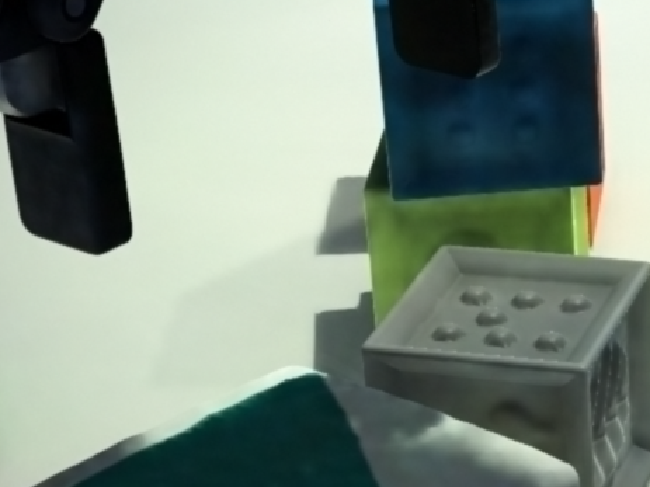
what's the gap in depth from point (x=284, y=462) to point (x=128, y=125)
=> Behind point (x=284, y=462), at a greater camera distance, sits point (x=128, y=125), by 0.382 m.
What depth does the camera see point (x=574, y=115) at?
=> The camera is separated from point (x=574, y=115) by 0.662 m.
Who's closer to the camera, point (x=153, y=188) or point (x=398, y=164)?
=> In the depth comparison of point (x=153, y=188) and point (x=398, y=164), the closer one is point (x=398, y=164).
How far off is point (x=383, y=202) from whoever took this picture?
=> The camera is separated from point (x=383, y=202) by 0.682 m.
